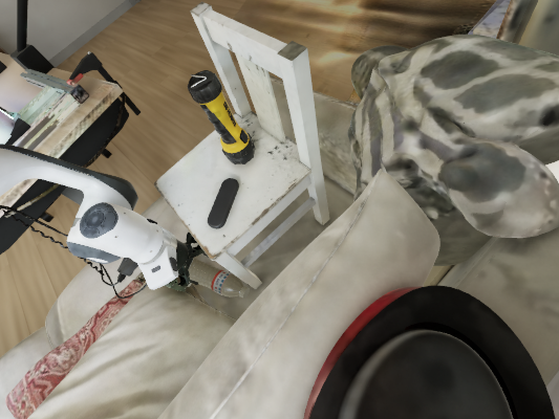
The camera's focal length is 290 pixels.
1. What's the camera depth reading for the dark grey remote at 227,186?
59.1 cm
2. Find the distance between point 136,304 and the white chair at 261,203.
39.6 cm
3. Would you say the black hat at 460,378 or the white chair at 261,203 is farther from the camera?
the white chair
